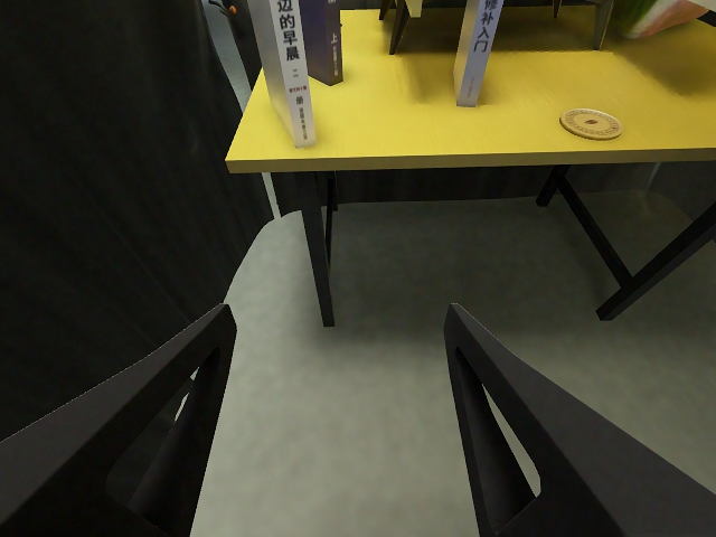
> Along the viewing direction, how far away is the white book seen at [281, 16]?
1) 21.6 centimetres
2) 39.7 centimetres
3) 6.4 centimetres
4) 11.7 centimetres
2
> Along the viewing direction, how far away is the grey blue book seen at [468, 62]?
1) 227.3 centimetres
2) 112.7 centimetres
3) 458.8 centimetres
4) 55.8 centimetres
4
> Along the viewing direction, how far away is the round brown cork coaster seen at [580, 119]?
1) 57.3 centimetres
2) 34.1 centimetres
1
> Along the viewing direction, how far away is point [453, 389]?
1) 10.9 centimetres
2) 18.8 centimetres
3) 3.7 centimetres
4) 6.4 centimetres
1
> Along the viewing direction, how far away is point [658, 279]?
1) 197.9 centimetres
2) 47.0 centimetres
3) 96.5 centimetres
3
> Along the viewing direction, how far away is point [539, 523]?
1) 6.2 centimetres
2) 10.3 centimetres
1
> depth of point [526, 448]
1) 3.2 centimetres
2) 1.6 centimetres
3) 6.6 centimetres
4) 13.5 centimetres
3
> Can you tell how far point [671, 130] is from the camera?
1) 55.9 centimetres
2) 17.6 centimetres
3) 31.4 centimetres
1
